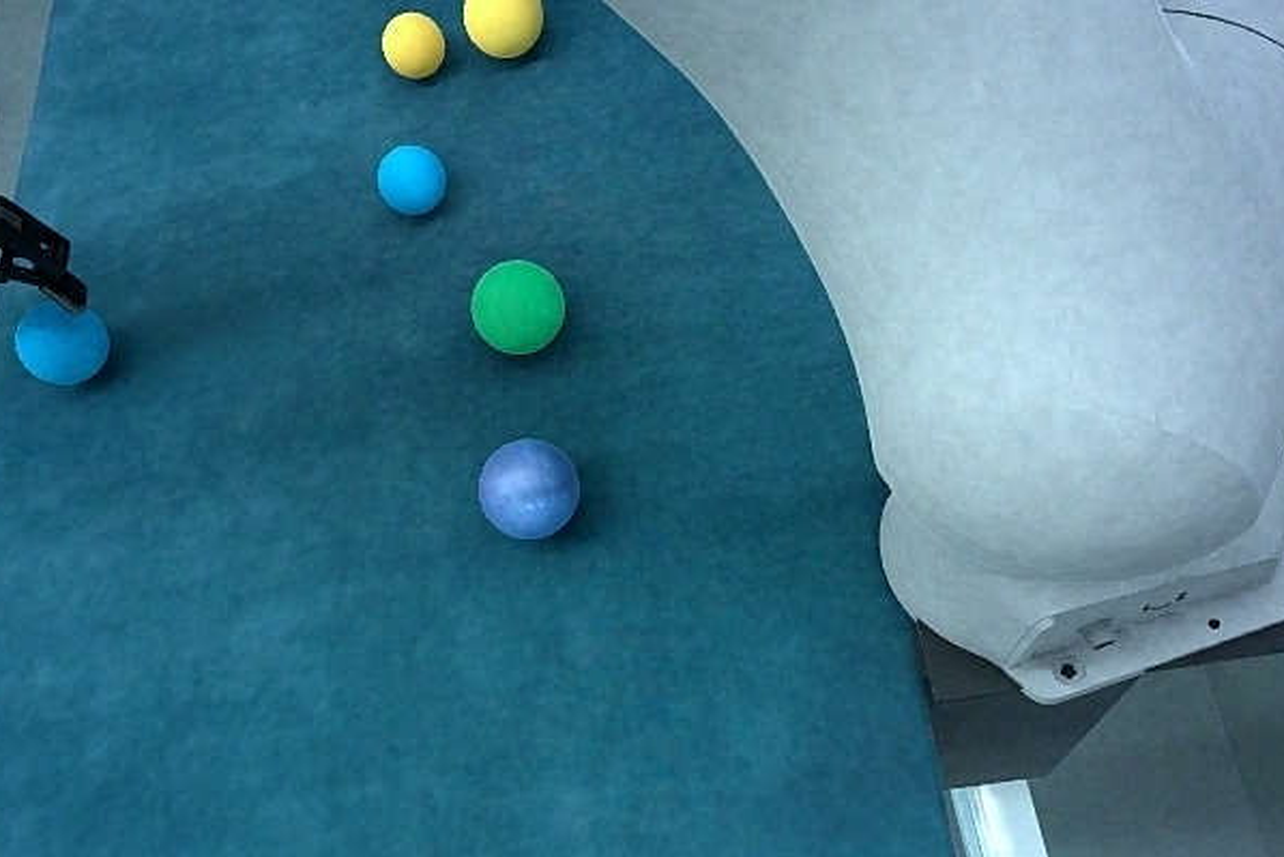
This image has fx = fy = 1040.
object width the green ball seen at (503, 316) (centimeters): 6.1
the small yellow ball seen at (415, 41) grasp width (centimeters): 4.9
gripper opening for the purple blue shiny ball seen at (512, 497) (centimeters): 6.1
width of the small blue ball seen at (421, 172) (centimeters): 5.0
